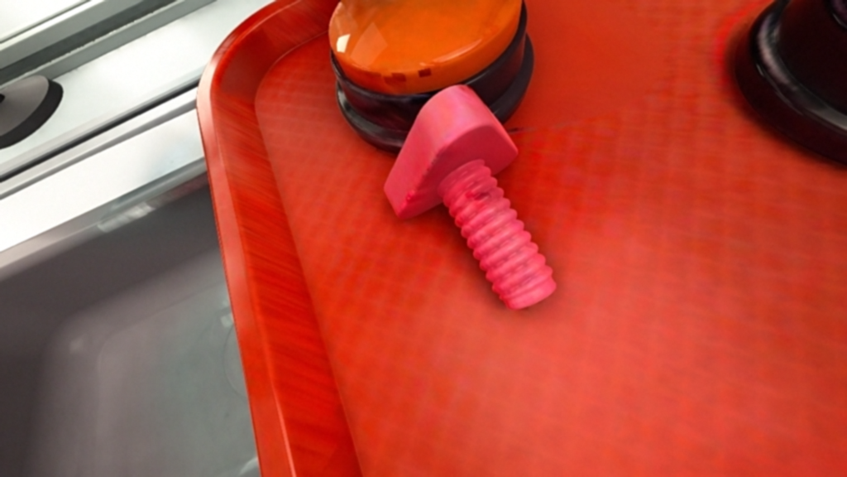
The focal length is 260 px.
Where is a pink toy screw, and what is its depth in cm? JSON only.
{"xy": [457, 132], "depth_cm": 5.9}
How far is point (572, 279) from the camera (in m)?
0.09
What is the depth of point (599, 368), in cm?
7.6
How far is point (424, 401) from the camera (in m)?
0.08
